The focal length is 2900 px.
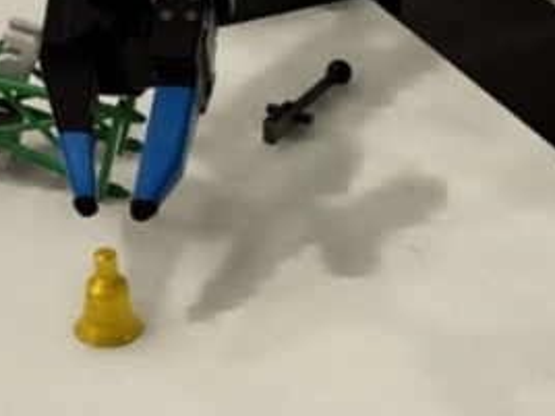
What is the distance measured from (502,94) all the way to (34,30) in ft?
3.419

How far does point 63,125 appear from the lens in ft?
3.702

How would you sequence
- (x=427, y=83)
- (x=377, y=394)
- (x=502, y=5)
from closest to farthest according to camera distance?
(x=377, y=394), (x=427, y=83), (x=502, y=5)

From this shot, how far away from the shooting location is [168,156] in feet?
3.669

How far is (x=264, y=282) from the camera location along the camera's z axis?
116.3 centimetres

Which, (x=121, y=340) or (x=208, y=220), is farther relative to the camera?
(x=208, y=220)

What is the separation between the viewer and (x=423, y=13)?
7.630ft

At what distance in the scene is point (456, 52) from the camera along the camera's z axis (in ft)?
7.447

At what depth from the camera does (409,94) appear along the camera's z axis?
4.240 feet

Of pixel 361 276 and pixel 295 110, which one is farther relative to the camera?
pixel 295 110

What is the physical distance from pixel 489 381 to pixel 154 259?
157 millimetres

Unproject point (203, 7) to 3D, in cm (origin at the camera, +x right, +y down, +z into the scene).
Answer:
(-2.9, -7.8, 113.4)

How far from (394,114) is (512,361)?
7.65 inches

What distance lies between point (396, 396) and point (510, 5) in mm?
1271

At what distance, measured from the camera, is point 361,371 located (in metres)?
1.110

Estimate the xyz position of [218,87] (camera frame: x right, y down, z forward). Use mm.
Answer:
(-26, -54, 1298)

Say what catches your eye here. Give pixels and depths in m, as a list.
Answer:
- black tapper (340, 75): 1.290 m
- bell (121, 321): 1.124 m

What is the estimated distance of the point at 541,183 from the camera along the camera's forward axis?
4.025 ft
